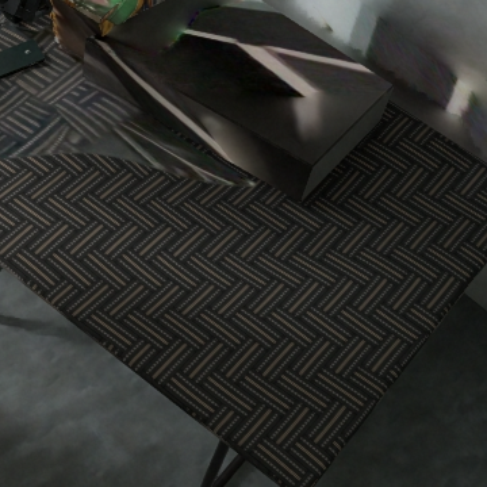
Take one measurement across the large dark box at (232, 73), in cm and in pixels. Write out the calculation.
True size: about 55.4 cm
Edges: (133, 16), (355, 144)
Size in pixels = sqrt((355 - 133)^2 + (144 - 16)^2) = 256 px
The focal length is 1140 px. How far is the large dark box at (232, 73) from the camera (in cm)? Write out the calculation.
Depth = focal length * true size / size in pixels = 1140 * 55.4 / 256 = 246.7 cm
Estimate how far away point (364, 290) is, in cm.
228.0
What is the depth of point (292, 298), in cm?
225.9
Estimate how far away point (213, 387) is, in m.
2.118
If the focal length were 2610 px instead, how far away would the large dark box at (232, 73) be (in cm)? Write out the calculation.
Depth = focal length * true size / size in pixels = 2610 * 55.4 / 256 = 564.8 cm
